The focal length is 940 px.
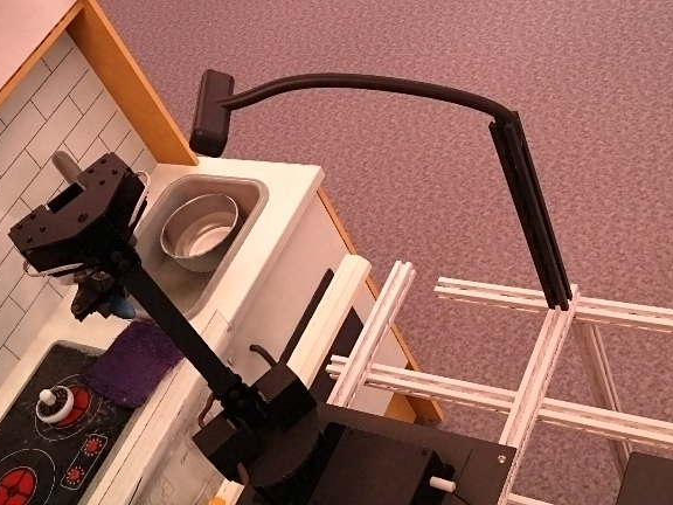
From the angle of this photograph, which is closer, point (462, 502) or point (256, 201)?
point (462, 502)

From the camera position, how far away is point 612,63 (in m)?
2.127

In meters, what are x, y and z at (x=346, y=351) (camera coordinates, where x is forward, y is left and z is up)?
(1.366, -0.014, -0.144)

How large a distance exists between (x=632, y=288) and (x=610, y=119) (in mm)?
462

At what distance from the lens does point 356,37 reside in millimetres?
2564

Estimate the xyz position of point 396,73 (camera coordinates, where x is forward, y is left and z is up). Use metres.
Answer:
(2.397, -0.154, 0.458)

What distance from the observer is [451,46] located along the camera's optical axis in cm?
238.7

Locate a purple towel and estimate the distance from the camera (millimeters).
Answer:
(143, 368), 1101 millimeters

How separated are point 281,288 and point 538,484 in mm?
615

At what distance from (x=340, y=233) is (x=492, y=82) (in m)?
1.056

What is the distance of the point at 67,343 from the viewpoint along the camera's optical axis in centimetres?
119.2

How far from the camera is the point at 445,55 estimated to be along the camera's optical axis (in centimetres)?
237.0

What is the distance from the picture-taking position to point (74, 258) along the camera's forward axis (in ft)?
2.316

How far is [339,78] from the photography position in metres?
0.751

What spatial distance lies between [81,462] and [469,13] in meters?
1.757

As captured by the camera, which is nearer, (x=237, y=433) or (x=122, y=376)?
(x=237, y=433)

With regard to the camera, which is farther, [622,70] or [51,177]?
[622,70]

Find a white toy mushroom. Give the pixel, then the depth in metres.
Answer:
[49, 413], 1.091 metres

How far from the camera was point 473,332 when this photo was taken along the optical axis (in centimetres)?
178.3
